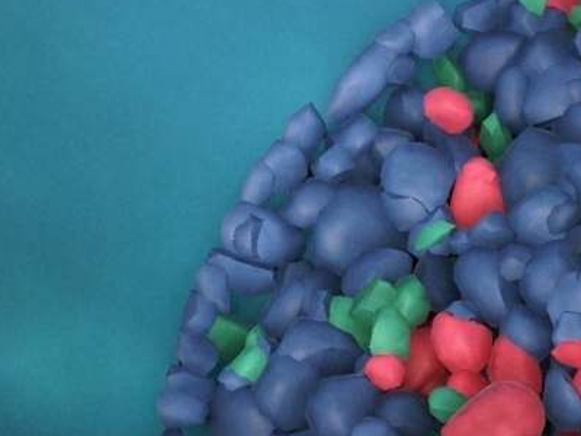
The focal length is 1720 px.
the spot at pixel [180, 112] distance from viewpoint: 16.8 cm
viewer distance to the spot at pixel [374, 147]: 17.8 cm
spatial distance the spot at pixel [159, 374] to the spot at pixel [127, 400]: 0.5 cm
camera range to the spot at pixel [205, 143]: 17.1 cm
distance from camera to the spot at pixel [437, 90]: 17.5 cm
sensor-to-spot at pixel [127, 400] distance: 16.1 cm
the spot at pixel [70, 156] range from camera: 15.9 cm
